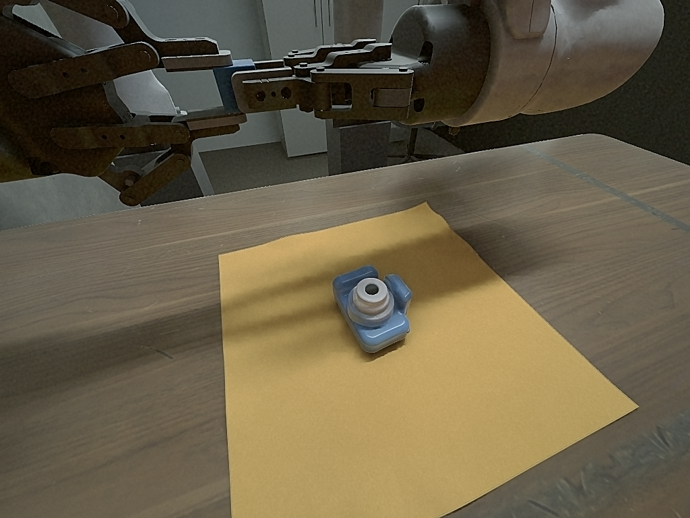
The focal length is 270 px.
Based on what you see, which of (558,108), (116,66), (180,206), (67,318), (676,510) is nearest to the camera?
(116,66)

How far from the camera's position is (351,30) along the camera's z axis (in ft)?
1.846

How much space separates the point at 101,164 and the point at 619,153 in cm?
81.1

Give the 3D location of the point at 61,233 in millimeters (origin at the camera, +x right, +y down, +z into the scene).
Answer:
(-399, -37, 377)

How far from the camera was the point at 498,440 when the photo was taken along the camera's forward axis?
7.65 inches

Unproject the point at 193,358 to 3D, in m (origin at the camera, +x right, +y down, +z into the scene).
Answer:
(-0.137, 0.090, 0.242)

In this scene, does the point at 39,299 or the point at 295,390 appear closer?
the point at 295,390

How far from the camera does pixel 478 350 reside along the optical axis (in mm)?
243

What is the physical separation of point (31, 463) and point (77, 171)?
20.7 cm

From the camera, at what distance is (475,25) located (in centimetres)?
17.8

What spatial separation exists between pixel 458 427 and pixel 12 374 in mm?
378

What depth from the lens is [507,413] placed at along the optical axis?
0.678 feet

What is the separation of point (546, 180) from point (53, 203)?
145.1 centimetres

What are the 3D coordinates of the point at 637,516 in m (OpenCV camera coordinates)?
(0.180, 0.159, 0.165)

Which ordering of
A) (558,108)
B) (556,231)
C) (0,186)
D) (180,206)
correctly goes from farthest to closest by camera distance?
(0,186) > (180,206) > (556,231) > (558,108)

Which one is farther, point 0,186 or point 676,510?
point 0,186

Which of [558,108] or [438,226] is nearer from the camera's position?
[558,108]

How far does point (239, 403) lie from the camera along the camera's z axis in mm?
213

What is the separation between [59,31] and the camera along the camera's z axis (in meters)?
0.447

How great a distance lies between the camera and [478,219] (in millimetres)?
386

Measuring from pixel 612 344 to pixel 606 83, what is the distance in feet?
0.750

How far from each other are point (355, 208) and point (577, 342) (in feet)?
0.982

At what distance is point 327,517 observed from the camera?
0.546 feet
